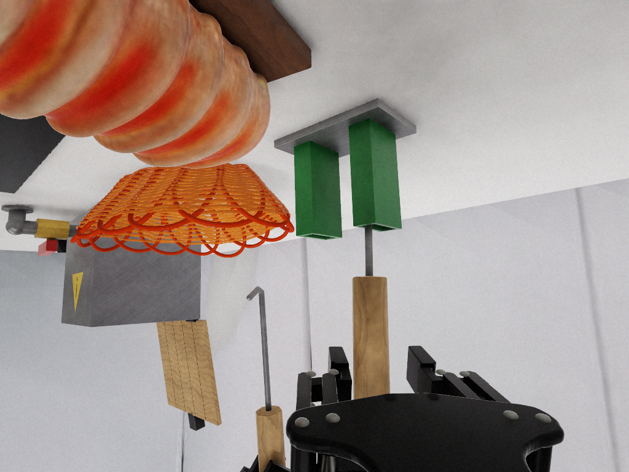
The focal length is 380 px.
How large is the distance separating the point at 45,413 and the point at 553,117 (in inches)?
39.19

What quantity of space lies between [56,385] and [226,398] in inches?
14.41

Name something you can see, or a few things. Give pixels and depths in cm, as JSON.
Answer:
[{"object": "box", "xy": [101, 284], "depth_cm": 36.8}, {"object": "rack", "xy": [376, 199], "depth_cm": 19.7}, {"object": "orange basket", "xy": [173, 187], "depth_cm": 24.0}]

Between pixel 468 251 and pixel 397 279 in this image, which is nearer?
pixel 468 251

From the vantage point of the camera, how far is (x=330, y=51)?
0.154 m

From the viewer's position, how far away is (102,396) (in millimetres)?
821

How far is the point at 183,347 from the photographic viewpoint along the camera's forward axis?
1.551ft

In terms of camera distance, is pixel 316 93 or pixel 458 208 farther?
pixel 458 208

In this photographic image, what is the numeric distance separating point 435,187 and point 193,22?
0.971 feet

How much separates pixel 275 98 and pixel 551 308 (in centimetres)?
36.1

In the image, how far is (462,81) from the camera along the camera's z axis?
0.180 meters

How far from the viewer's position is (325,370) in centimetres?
60.2

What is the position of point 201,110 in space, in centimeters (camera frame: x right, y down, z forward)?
(-3.4, -3.8, 11.4)

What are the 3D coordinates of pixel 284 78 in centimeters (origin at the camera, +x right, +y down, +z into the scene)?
(-1.4, -7.2, 17.3)

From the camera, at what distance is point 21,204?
374mm

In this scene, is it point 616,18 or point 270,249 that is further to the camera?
point 270,249

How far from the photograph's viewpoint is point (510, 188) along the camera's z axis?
37.5 cm

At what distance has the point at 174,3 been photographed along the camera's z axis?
0.326 feet
